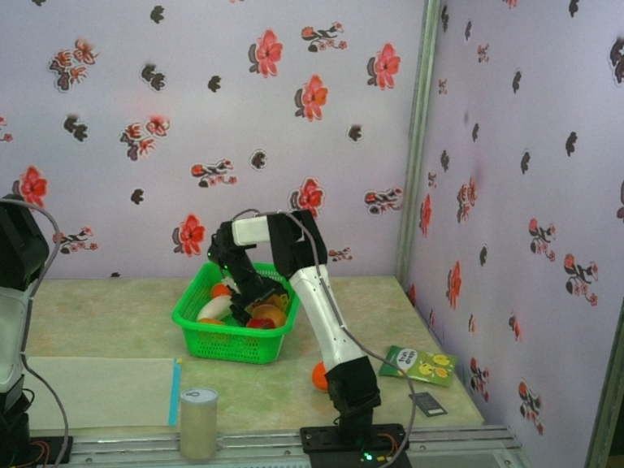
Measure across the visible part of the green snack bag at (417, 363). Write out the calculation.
Physical size ≈ 15.3 cm
Edges: (385, 356), (453, 371)
Apparent size = √((453 − 385)² + (371 − 356)²) = 70 px
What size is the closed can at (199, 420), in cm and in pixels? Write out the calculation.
Physical size ≈ 12.5 cm
Edges: (199, 387), (199, 459)
Apparent size = 459 − 387 = 72 px
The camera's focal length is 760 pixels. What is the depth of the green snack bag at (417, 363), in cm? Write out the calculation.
Depth = focal length × physical size / apparent size = 760 × 15.3 / 70 = 166.1 cm
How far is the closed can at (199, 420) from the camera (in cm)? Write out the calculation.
Depth = focal length × physical size / apparent size = 760 × 12.5 / 72 = 131.9 cm
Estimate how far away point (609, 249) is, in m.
1.165
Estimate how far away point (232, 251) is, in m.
1.677
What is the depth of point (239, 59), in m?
1.927
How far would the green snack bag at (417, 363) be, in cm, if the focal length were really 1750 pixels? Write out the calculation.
Depth = focal length × physical size / apparent size = 1750 × 15.3 / 70 = 382.5 cm
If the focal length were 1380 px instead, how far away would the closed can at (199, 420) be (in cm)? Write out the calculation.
Depth = focal length × physical size / apparent size = 1380 × 12.5 / 72 = 239.6 cm
